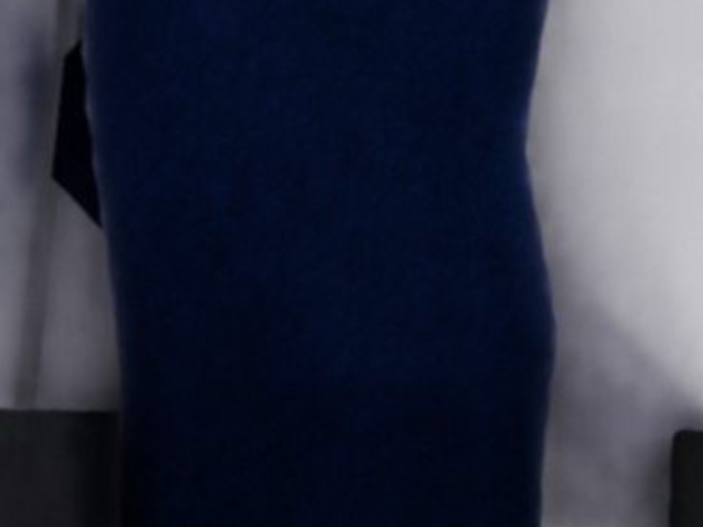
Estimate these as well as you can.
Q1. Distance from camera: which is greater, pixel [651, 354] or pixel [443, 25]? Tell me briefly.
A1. Pixel [651, 354] is the more distant one.

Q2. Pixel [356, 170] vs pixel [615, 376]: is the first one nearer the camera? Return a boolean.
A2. True

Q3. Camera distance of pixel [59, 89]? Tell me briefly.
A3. I'd estimate 0.090 m.

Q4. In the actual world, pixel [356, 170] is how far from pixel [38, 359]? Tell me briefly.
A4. Looks like 0.050 m.

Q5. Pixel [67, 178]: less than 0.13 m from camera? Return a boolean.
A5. True

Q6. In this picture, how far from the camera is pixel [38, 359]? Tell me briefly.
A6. The depth is 0.093 m.

